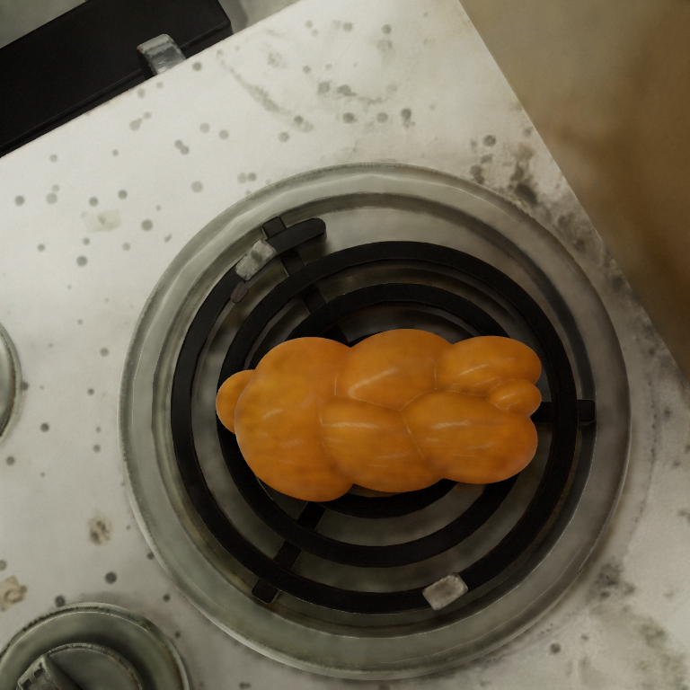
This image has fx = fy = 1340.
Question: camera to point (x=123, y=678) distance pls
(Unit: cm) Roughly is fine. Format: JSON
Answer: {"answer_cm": 33}

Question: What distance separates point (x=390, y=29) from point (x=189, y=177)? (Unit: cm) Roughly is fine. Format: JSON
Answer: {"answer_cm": 7}

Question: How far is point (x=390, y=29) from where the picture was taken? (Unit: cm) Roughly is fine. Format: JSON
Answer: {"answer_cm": 37}

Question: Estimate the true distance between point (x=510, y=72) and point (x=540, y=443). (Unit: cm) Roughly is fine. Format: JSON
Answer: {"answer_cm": 10}

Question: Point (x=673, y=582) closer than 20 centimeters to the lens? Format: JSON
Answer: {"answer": false}

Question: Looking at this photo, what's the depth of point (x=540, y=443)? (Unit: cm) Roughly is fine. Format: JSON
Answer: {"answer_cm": 35}

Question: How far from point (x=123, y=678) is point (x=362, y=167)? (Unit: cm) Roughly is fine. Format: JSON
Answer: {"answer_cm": 14}

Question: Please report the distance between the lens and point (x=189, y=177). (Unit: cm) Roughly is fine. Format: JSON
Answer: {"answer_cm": 37}

